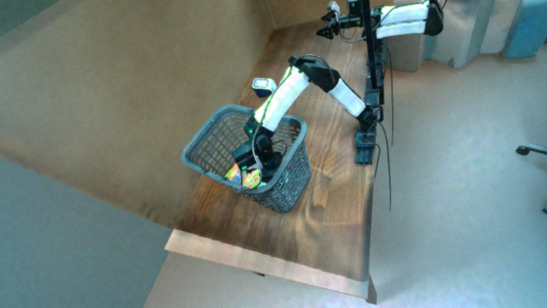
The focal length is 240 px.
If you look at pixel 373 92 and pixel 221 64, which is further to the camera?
pixel 221 64

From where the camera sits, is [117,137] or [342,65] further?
[342,65]

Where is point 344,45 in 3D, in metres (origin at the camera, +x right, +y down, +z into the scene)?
(0.421, -0.642, 1.425)

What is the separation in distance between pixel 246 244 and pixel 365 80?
0.935 m

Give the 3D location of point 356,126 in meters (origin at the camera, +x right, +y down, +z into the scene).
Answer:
(0.363, -0.120, 1.042)

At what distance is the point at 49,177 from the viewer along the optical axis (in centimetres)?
69.5

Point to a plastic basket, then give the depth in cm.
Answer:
[268,196], 74.8 cm

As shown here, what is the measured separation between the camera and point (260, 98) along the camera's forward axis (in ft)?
4.665

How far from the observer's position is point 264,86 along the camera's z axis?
55.32 inches

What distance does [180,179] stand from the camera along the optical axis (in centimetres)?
111.8

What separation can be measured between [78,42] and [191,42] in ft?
1.584

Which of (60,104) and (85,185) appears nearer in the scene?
(60,104)

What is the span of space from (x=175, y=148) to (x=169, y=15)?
1.813 feet

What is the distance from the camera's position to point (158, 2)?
0.981 m

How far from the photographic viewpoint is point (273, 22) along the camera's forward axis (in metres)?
1.840

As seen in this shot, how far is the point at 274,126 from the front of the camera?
0.701 m

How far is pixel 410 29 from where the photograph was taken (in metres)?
1.046

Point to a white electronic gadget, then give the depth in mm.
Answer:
(267, 89), 1345 mm

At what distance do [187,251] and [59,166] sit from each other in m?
0.525
